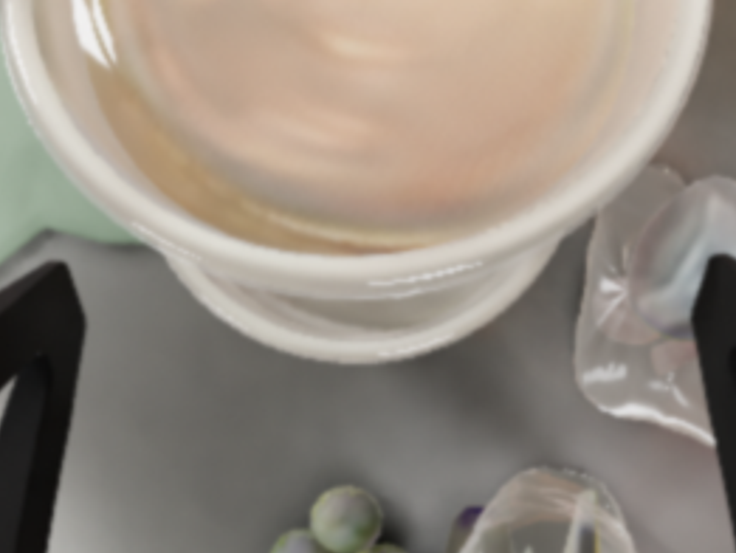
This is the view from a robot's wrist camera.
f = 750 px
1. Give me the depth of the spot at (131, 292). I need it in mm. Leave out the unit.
233
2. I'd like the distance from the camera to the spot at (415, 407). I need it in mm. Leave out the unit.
228
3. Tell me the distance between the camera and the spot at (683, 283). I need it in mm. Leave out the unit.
151
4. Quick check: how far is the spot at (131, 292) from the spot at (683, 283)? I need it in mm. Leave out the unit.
164
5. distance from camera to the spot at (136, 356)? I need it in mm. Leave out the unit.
231
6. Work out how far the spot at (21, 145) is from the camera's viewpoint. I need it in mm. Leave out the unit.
221
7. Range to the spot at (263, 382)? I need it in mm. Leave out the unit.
229
